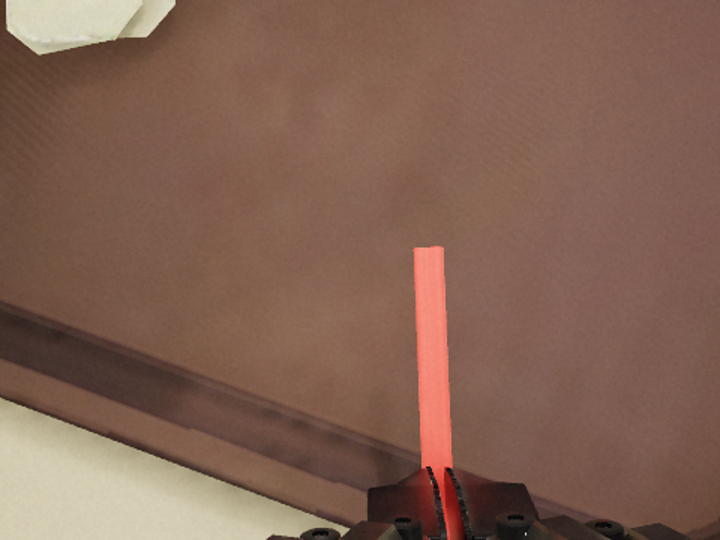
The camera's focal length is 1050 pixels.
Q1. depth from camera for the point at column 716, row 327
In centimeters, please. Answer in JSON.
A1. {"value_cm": 29.3}

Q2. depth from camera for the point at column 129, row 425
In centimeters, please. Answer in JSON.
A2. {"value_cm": 27.4}

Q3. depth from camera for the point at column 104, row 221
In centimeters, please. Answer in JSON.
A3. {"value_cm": 30.4}

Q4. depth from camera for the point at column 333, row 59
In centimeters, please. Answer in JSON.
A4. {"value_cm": 31.2}

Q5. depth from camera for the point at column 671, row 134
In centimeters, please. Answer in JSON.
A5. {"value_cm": 30.4}

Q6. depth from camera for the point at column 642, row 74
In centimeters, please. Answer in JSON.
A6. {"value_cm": 30.8}

